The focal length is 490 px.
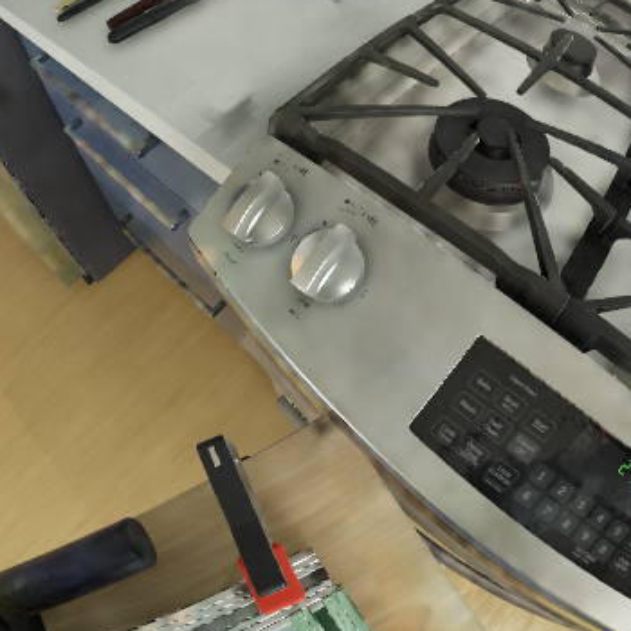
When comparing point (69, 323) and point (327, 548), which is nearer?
point (327, 548)

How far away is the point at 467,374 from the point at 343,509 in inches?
5.08

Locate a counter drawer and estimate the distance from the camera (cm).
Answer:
(132,188), 69.1 cm

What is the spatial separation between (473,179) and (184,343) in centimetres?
105.3

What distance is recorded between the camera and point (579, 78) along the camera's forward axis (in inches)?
15.87

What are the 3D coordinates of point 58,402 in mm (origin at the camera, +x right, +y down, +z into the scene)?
(-714, 257, 1239)

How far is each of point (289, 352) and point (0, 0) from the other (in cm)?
77.3

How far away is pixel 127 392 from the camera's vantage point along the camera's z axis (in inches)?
49.37

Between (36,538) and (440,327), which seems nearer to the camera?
(440,327)

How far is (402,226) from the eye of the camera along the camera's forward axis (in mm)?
348

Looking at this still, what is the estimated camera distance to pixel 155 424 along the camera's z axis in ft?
4.003

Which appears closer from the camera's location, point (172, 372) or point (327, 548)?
point (327, 548)

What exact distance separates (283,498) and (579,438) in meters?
0.210

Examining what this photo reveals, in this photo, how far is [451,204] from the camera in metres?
0.421

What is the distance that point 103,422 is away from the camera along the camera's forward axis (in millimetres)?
1220

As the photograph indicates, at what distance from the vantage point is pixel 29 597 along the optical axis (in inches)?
10.18

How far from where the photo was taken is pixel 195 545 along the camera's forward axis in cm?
32.0

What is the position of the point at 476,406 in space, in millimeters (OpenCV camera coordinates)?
(110, 64, 323)
